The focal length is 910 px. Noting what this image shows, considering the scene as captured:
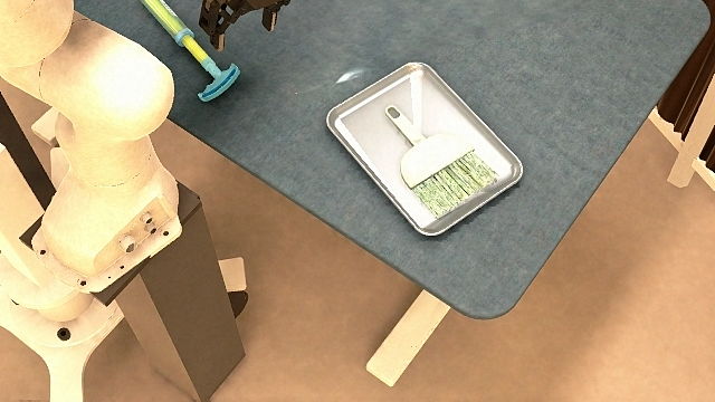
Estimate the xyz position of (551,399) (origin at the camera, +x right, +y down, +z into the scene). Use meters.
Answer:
(0.415, 0.425, 1.956)

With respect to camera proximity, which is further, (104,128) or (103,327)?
(103,327)

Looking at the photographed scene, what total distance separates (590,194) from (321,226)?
2.935ft

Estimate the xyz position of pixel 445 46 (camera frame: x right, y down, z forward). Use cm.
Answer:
(14.5, -25.5, 150.5)

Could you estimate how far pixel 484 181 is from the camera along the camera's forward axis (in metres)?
1.371

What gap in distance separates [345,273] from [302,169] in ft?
2.424

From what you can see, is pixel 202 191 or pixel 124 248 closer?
pixel 124 248

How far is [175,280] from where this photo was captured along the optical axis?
57.74 inches

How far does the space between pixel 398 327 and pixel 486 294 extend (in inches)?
28.56

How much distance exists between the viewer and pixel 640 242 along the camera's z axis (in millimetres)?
2139

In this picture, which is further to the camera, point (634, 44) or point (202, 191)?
point (202, 191)

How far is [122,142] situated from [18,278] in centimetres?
70.1

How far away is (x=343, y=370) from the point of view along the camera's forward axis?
198.2 centimetres

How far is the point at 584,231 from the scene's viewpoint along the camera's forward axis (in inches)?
84.70

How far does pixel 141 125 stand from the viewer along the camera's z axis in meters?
1.017

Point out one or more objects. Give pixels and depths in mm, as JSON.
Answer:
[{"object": "hand brush", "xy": [444, 152], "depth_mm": 1393}]

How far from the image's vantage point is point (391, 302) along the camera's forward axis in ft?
6.760

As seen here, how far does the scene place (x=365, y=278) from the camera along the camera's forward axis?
208.8 centimetres
